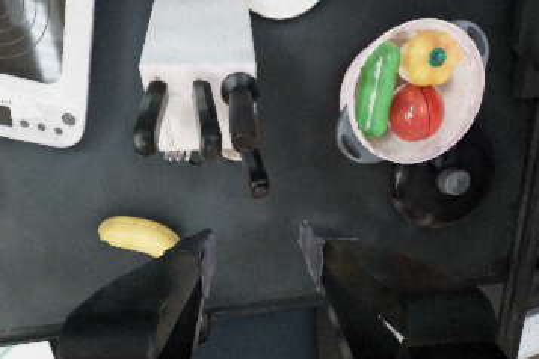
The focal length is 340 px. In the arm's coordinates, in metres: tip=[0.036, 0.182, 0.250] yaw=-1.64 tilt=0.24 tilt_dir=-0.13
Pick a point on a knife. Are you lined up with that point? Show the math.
Knife: at (251, 162)
Where the gripper would land: (239, 155)
Offset right in the image ≈ 0.003 m
Offset up in the image ≈ 0.017 m (as if seen from straight overhead; perspective puts the point's pixel below the landing spot)
Image right, in the arm's axes = (cos(yaw), sin(yaw)) = (cos(-1.64), sin(-1.64)) = (-0.069, -0.998)
Image up, in the arm's axes = (-sin(yaw), cos(yaw)) = (0.998, -0.069)
Move = offset right × image right + offset up × image up = 0.003 × (-0.069, -0.998) + 0.017 × (0.998, -0.069) = (0.017, -0.004) m
New position = tip + move = (0.036, 0.182) + (0.017, -0.004) = (0.053, 0.178) m
Length of the move = √(0.017² + (-0.004)²) = 0.017 m
Lined up (within 0.02 m)? 0.017 < 0.02, so yes
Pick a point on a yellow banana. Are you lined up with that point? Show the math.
Yellow banana: at (156, 233)
Where the gripper would land: (239, 155)
Offset right in the image ≈ -0.087 m
Offset up in the image ≈ -0.070 m
Image right, in the arm's axes = (cos(yaw), sin(yaw)) = (cos(-1.64), sin(-1.64)) = (-0.069, -0.998)
Image up, in the arm's axes = (-sin(yaw), cos(yaw)) = (0.998, -0.069)
Move = offset right × image right + offset up × image up = -0.087 × (-0.069, -0.998) + (-0.070) × (0.998, -0.069) = (-0.064, 0.092) m
New position = tip + move = (0.036, 0.182) + (-0.064, 0.092) = (-0.028, 0.274) m
Length of the move = √((-0.064)² + 0.092²) = 0.112 m
Lined up (within 0.02 m)? 0.112 ≥ 0.02, so no
